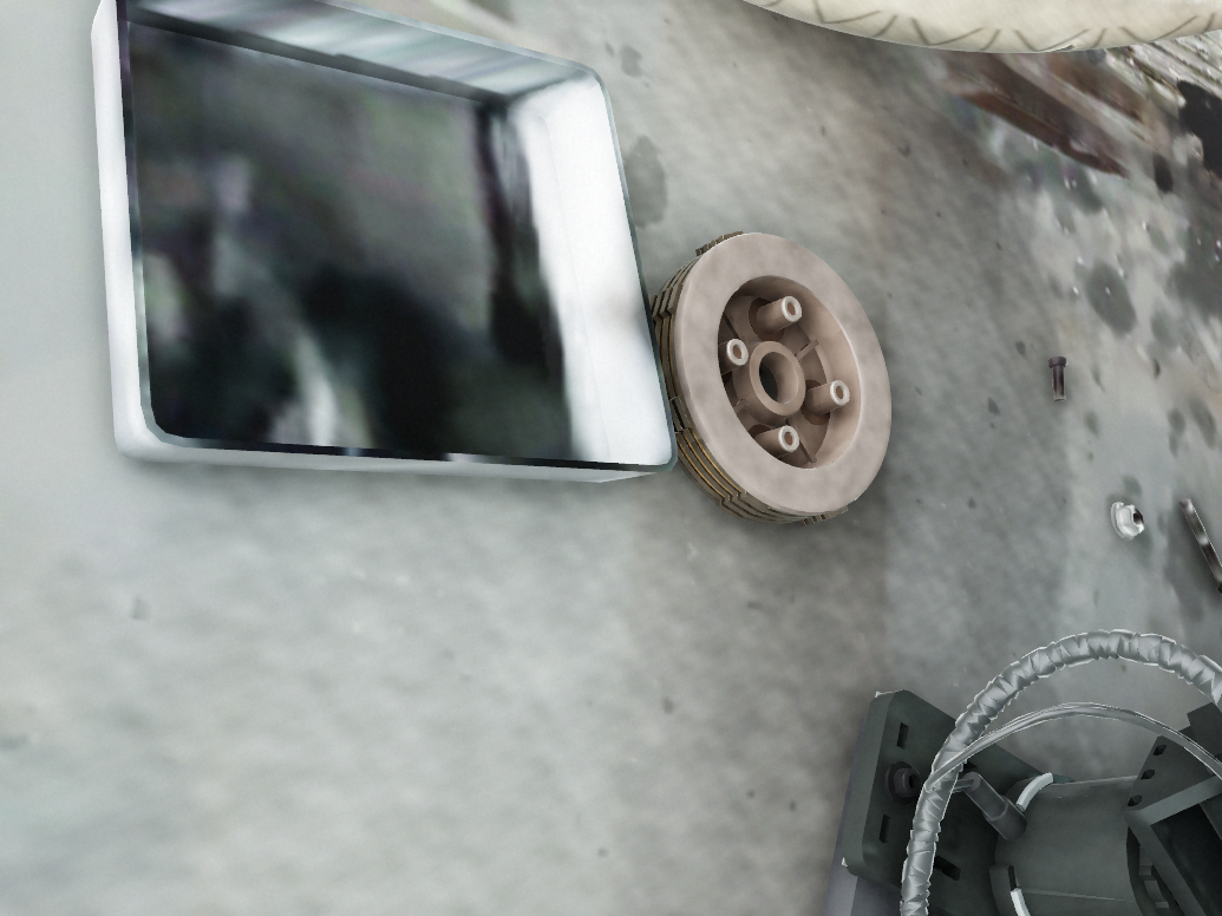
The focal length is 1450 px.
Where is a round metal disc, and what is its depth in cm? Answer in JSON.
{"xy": [842, 424], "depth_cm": 54.7}
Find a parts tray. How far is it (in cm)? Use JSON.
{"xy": [305, 192], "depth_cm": 42.4}
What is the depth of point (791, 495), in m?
0.51
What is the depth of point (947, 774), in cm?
49.7
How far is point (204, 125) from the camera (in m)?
0.41
